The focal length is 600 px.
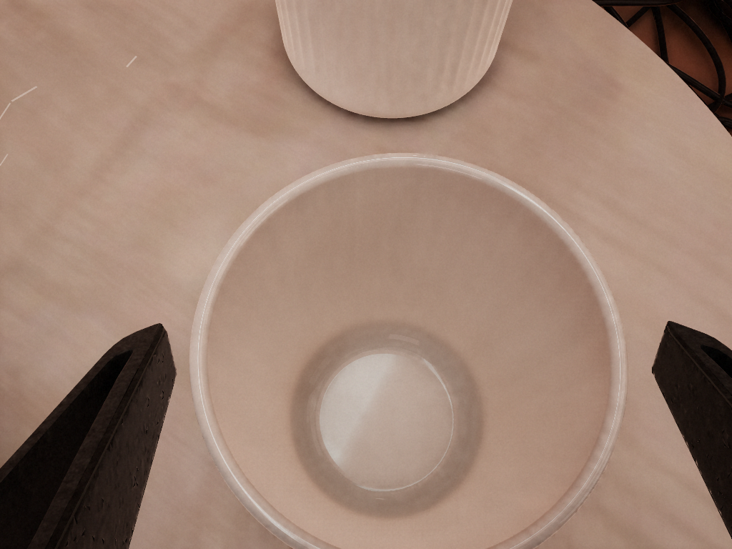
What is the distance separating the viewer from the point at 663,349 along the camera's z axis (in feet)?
0.393

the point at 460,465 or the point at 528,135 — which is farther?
the point at 528,135

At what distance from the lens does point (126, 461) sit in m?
0.096

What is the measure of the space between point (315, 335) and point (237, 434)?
0.072 meters

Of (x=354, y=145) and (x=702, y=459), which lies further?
(x=354, y=145)

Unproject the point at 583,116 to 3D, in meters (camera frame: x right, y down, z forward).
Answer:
(0.086, -0.062, 0.239)

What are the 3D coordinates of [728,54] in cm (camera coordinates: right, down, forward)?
(36.4, -22.1, 60.8)

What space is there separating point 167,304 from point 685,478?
179mm

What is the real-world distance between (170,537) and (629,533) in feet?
0.459

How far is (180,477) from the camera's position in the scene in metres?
0.189

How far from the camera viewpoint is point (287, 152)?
0.760ft

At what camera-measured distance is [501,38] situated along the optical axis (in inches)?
9.95

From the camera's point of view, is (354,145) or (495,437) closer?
(495,437)

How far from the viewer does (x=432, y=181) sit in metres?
0.117

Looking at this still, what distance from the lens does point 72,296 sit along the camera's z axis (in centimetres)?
21.0

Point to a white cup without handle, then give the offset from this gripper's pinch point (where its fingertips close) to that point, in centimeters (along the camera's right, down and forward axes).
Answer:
(475, 424), offset (2.3, 3.0, 6.0)

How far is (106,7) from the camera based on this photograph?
0.256 meters

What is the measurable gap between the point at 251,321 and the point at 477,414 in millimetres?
90
